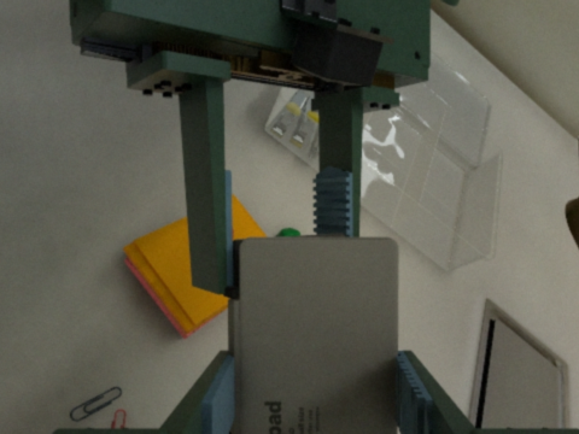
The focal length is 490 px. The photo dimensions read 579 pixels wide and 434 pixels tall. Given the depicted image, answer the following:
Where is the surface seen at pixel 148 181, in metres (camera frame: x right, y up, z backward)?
(-0.122, 0.031, -0.433)

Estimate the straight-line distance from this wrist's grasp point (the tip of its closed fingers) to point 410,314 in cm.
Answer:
34.3

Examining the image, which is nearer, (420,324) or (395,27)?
(395,27)

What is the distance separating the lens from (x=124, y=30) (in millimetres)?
167

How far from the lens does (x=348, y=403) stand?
18.0cm

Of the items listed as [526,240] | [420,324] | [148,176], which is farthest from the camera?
[526,240]

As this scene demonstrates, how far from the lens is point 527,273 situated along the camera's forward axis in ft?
2.199

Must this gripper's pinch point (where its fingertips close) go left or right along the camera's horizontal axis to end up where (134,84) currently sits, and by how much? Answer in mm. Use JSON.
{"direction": "left", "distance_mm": 68}

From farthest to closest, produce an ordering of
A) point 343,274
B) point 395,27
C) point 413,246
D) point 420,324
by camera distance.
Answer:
point 413,246
point 420,324
point 395,27
point 343,274

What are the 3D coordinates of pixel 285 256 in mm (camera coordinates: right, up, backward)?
(-1, -14, -179)

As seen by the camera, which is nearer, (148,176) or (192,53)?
(192,53)

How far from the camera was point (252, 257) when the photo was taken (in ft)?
0.591

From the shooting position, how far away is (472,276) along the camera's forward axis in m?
0.599

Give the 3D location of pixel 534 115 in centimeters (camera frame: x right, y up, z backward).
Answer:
(53.4, 22.2, -104.0)

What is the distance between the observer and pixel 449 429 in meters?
0.121

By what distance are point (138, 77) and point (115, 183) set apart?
0.251 metres

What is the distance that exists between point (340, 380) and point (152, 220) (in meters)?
0.274

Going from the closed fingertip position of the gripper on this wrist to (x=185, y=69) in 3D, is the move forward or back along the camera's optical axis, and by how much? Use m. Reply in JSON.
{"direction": "back", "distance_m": 0.020}

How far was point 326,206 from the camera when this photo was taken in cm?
23.2

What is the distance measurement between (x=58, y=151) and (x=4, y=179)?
49 millimetres

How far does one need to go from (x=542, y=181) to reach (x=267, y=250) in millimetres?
835

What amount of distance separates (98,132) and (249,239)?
30.7 cm

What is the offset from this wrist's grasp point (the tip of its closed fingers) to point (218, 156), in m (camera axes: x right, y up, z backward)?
(-0.036, 0.086, 0.004)

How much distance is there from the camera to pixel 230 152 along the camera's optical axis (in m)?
0.503

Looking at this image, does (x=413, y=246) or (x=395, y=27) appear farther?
(x=413, y=246)

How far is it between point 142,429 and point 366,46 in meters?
0.137

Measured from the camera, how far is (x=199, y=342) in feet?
1.228
